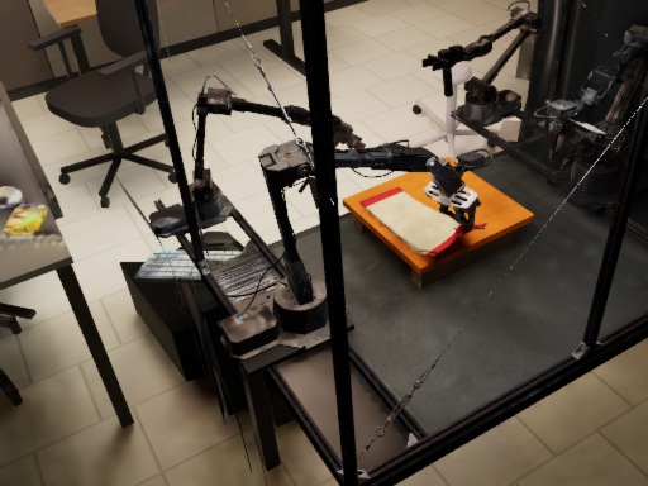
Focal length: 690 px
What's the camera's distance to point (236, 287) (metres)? 1.76 m
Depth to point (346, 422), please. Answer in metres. 1.15 m
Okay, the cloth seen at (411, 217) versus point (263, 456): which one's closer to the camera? the cloth seen at (411, 217)
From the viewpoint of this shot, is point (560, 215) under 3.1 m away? yes
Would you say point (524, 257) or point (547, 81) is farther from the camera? point (547, 81)
